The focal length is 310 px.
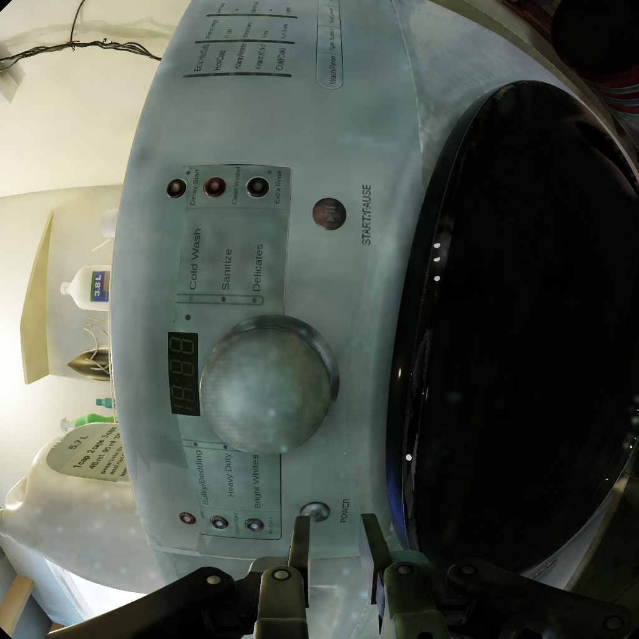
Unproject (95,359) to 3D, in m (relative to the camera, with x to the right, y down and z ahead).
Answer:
(-0.729, 0.129, 0.806)

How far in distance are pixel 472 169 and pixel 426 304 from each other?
7.5 cm

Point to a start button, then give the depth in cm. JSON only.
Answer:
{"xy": [325, 211], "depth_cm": 13.3}

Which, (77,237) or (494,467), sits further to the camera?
(77,237)

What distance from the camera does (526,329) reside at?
0.421ft

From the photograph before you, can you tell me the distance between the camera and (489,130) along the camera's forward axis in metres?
0.13

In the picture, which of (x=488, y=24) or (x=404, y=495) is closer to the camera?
(x=404, y=495)

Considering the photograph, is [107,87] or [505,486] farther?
[107,87]

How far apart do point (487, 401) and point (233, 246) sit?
137mm

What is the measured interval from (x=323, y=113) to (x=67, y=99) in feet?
2.27

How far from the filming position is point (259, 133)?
5.06 inches

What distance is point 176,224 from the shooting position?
0.414 feet

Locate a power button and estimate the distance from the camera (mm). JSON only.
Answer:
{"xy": [316, 512], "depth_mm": 143}

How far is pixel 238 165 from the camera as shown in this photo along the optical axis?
0.13 metres

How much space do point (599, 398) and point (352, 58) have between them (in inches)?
11.73

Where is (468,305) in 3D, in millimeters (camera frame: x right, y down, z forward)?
(66, -6, 125)

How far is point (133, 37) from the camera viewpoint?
271 millimetres

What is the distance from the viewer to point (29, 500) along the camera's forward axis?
0.17 meters

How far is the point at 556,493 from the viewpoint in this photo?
0.16 meters

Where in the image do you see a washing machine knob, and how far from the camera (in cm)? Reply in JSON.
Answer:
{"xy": [256, 370], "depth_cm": 10.8}
